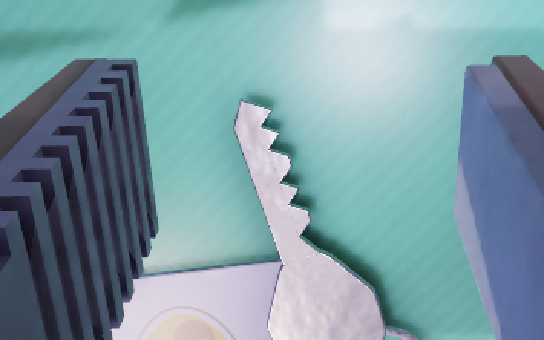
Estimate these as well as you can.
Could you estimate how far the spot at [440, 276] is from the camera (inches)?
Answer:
5.9 inches
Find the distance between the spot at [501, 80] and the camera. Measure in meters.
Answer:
0.068 meters
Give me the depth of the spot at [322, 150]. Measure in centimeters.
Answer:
14.6 centimeters
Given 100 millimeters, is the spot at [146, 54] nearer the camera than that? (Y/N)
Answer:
N
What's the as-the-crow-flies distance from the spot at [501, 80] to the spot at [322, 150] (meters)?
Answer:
0.079 meters
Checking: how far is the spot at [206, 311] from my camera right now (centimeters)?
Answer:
15.2 centimeters
